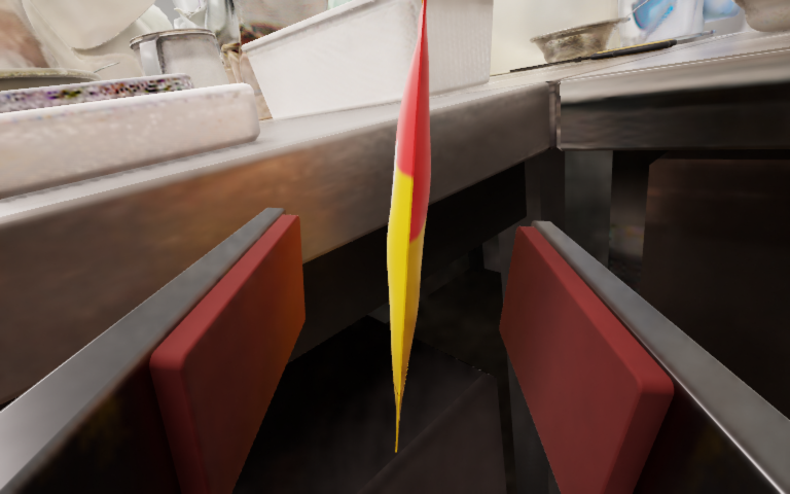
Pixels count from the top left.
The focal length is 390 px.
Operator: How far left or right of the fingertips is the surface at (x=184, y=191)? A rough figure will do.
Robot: Left: 6 cm
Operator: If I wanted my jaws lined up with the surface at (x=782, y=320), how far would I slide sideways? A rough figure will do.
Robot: Right: 20 cm
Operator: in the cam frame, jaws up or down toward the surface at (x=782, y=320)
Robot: Down
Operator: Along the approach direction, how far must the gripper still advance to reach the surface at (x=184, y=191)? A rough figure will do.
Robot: ~3 cm
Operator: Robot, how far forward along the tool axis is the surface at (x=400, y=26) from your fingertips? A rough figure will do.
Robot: ~25 cm
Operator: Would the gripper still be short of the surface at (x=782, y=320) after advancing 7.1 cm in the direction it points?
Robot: Yes
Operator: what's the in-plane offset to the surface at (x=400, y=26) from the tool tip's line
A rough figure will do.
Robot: Left: 0 cm, then up: 7 cm
